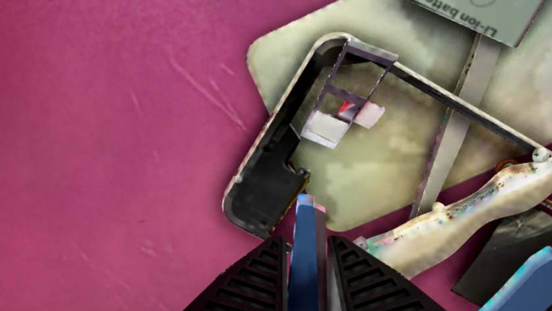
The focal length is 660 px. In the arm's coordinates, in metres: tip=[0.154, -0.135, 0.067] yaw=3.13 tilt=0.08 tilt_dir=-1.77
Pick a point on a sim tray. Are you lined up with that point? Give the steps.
Sim tray: pixel (318, 123)
Where the gripper would land: (294, 197)
Gap right in the image ~ 0.007 m
Gap up in the image ~ 0.029 m
Image right, in the arm's axes = (cos(yaw), sin(yaw)) = (cos(3.13), sin(3.13)) = (-1.000, 0.012)
Image up, in the arm's axes = (-sin(yaw), cos(yaw)) = (-0.012, -1.000)
Move = gap right * image right + gap up * image up = 0.007 * (-1.000, 0.012) + 0.029 * (-0.012, -1.000) = (-0.007, -0.029) m
Target = tip + move = (0.154, -0.135) + (-0.007, -0.029) = (0.147, -0.164) m
Distance to move = sqrt((-0.007)**2 + (-0.029)**2) = 0.030 m
Lined up (within 0.02 m)? 0.030 >= 0.02, so no
